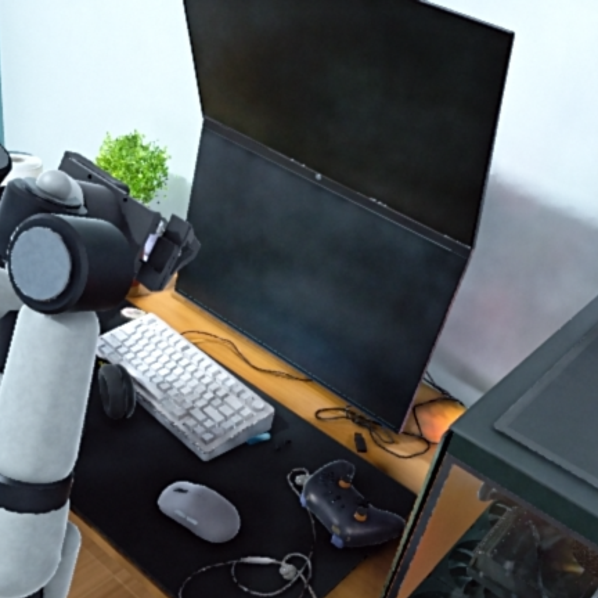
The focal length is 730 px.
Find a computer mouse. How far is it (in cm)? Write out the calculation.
Pixel: (215, 519)
Edges: (167, 487), (236, 533)
Apparent size = √((236 - 167)² + (533 - 487)²) = 83 px
Real size ≈ 11.6 cm
Depth = focal length × real size / apparent size = 730 × 11.6 / 83 = 102.0 cm
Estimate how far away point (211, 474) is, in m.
1.052
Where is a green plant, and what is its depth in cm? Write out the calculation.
Pixel: (119, 157)
Edges: (101, 145), (161, 178)
Apparent size = √((161 - 101)² + (178 - 145)²) = 68 px
Real size ≈ 14.9 cm
Depth = focal length × real size / apparent size = 730 × 14.9 / 68 = 160.0 cm
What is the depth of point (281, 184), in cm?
116.6
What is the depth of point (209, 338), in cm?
133.2
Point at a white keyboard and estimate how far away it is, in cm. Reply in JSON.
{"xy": [220, 410], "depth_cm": 111.4}
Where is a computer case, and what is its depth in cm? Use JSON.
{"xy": [564, 573], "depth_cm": 62.1}
